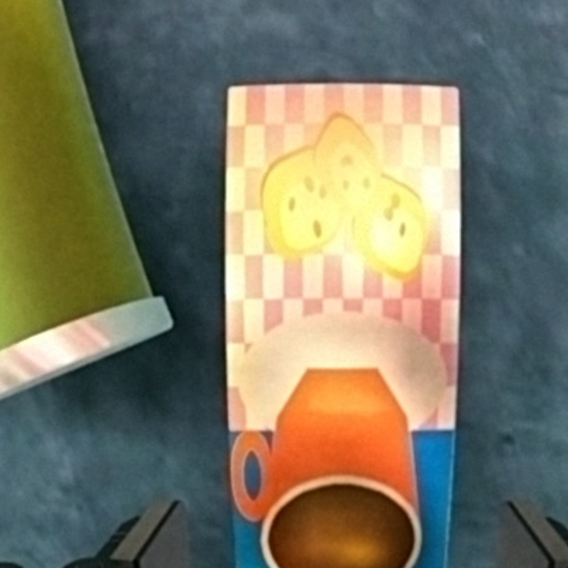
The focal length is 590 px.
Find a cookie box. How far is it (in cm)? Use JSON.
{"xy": [320, 336], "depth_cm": 13.0}
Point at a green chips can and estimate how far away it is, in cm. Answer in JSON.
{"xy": [51, 240], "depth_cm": 11.5}
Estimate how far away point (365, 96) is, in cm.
12.1
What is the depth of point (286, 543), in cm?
13.8
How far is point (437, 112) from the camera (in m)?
0.122
